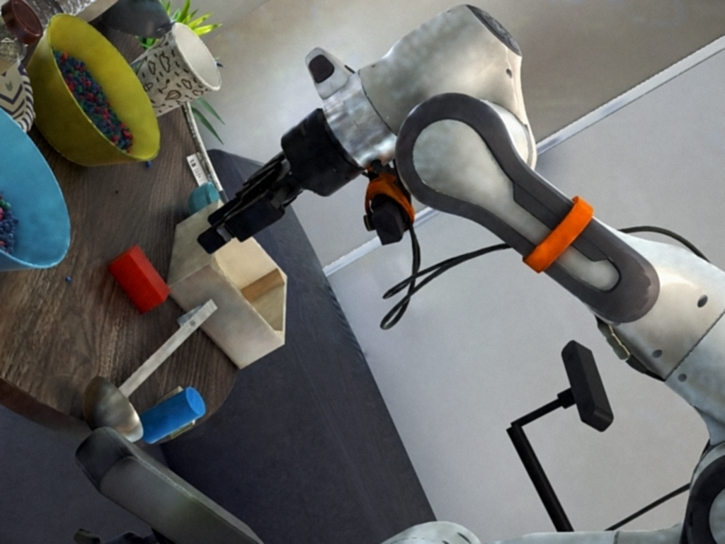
Camera-to-blue block located at (153,428) range? In m, please. Use a full sentence. -> The blue block located at (153,428) appears at a camera distance of 1.25 m.
Could you estimate how far the red block located at (130,280) is from the camera? In m, please. Use a full sentence. -> The distance between the lens and the red block located at (130,280) is 1.36 m.
Tell me the distance from the viewpoint to the yellow bowl located at (76,38). In m, please. Use a full sentence. -> The camera sees the yellow bowl located at (76,38) at a depth of 1.45 m.
Roughly how much farther back than the spot at pixel (136,484) is the blue bowl located at (52,224)? In m, please. Use a full sentence. -> The depth gap between the spot at pixel (136,484) and the farther blue bowl located at (52,224) is 0.37 m.
How far apart, point to point, are the red block located at (130,280) and the spot at pixel (195,130)? In m, please. Use a full sentence. -> The red block located at (130,280) and the spot at pixel (195,130) sit about 0.37 m from each other.
